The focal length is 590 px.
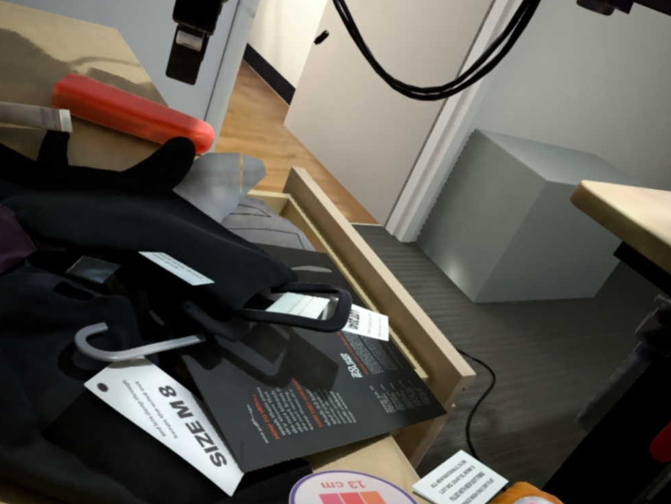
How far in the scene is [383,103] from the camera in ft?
7.801

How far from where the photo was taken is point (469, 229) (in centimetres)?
214.6

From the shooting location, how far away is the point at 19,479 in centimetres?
19.2

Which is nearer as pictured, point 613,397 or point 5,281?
point 5,281

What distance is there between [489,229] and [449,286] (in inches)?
10.11

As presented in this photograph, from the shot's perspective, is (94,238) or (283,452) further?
(94,238)

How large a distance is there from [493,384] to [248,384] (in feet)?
5.284

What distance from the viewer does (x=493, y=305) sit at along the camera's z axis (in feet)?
7.133

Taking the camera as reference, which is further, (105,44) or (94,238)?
(105,44)

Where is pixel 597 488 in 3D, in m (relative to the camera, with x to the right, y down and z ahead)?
(0.303, 0.273, 0.685)

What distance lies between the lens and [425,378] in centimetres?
55.8

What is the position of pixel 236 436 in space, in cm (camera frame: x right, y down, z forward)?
(-3.5, 6.6, 21.2)

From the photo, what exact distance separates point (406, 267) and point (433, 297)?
0.172 meters

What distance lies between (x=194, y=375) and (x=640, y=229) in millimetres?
519

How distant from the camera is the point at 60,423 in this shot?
0.198 metres

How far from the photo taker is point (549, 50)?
6.886 ft

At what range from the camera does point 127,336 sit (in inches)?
8.72
